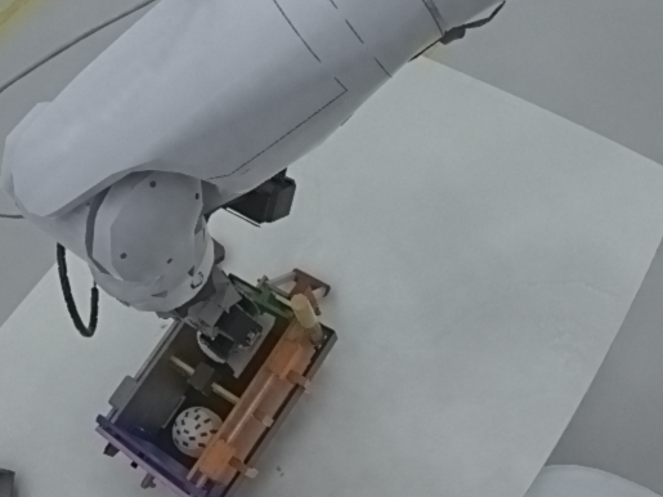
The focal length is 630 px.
farther from lens, the spot at column 402, row 139 or the spot at column 600, row 102	The spot at column 600, row 102
far object the spot at column 218, row 218 vs the spot at column 636, row 115	The spot at column 636, row 115
farther one between the spot at column 507, row 37 and the spot at column 398, row 247	The spot at column 507, row 37
the spot at column 428, row 146 camera distance	74cm
